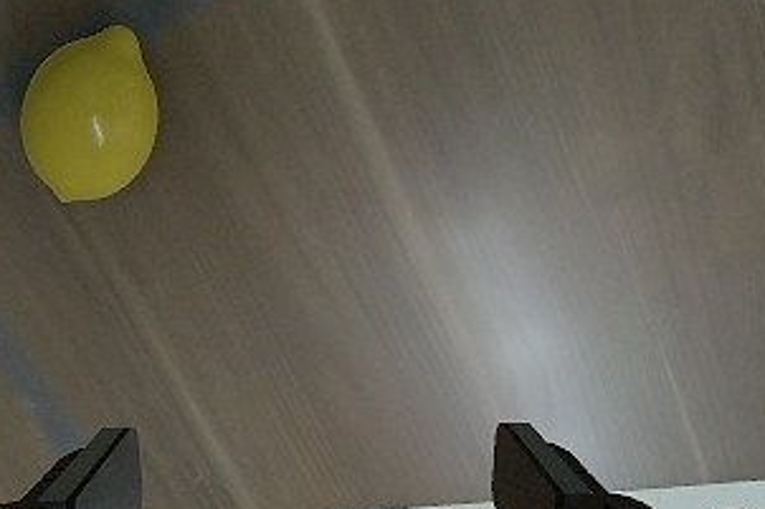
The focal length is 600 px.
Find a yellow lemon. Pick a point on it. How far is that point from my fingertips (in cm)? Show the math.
Where the fingertips would meet: pixel (317, 452), depth ≈ 15.1 cm
Yellow lemon: pixel (102, 102), depth ≈ 28.1 cm
Forward = object depth − fingertip depth = 28.1 − 15.1 = 13.0 cm
Right of the fingertips ≈ -10.4 cm
Down from the fingertips ≈ -14.0 cm
Distance = √(forward² + right² + down²) = √(13.0² + (-10.4)² + (-14.0)²) = 21.8 cm
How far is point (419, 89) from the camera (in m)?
0.335
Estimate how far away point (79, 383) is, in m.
0.380
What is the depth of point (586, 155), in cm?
34.5
